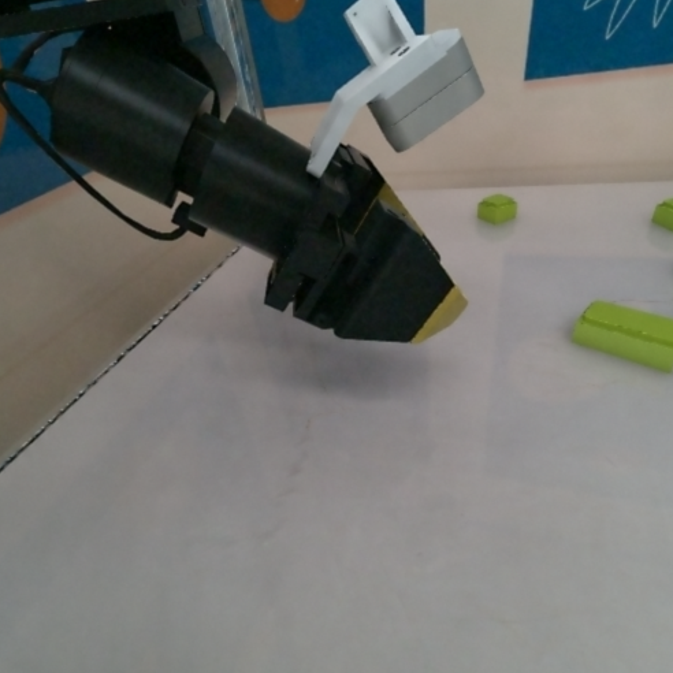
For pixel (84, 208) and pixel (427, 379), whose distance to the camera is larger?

Pixel (84, 208).

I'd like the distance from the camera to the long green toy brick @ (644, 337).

~29.0 cm.

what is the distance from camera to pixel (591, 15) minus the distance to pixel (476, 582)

~31.3 cm.

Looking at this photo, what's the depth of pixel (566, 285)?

~39.2 cm.

